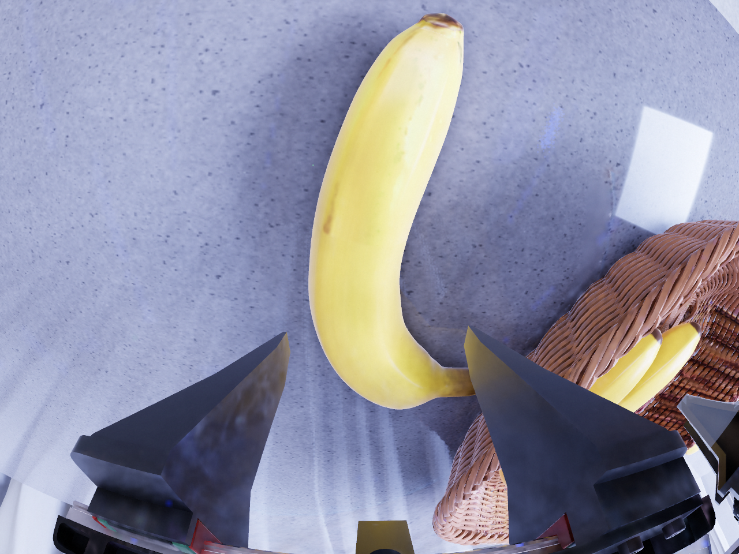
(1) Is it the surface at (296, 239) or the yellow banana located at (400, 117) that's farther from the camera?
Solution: The surface at (296, 239).
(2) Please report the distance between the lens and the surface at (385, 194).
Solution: 4.9 inches.
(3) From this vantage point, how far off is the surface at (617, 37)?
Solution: 4.8 inches.
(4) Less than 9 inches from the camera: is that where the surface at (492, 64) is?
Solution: Yes.
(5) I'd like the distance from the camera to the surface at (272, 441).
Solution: 10.2 inches.
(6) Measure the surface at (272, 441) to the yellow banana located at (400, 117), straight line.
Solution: 9.8 inches.
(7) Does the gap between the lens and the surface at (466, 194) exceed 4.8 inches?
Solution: Yes.
